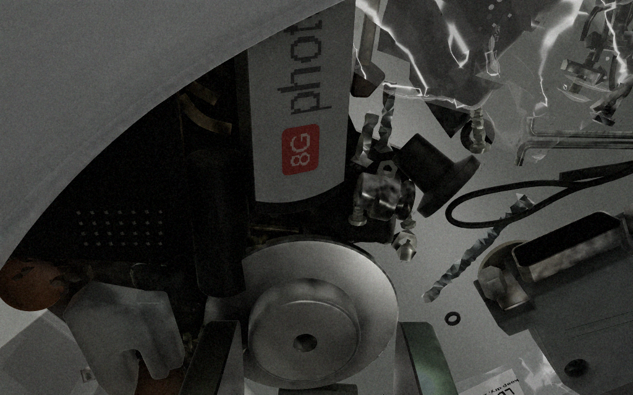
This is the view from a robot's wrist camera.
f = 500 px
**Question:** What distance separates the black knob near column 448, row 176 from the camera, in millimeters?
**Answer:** about 97 millimeters

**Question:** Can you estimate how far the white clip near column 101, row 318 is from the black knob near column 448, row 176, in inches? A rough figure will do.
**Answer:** about 3 inches

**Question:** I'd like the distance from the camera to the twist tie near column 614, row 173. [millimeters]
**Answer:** about 108 millimeters

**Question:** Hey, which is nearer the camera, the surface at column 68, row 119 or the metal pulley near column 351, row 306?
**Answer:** the surface at column 68, row 119

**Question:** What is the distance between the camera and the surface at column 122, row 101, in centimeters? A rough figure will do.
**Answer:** about 4 centimeters

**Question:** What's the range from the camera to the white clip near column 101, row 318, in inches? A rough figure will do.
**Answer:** about 4 inches

